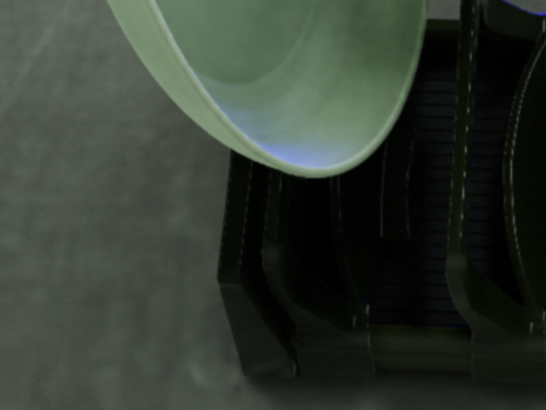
[request] How far away does the spot at column 308, row 225 sit from the point where this was shot?
(A) 31.9 in
(B) 63.4 in
[reply] A
[request] Is the spot at column 518, row 62 nearer than 80 in to the camera or not?
(A) No
(B) Yes
[reply] B
[request] How far from the spot at column 518, row 62 is the spot at column 35, row 332?
(A) 6.8 in
(B) 3.5 in
[reply] A
[request] Does the spot at column 35, row 332 lie beyond 20 in of the camera?
(A) No
(B) Yes
[reply] B
[request] How far is the spot at column 421, row 406 to the spot at column 308, row 225?
(A) 2.6 in
(B) 4.6 in
[reply] A
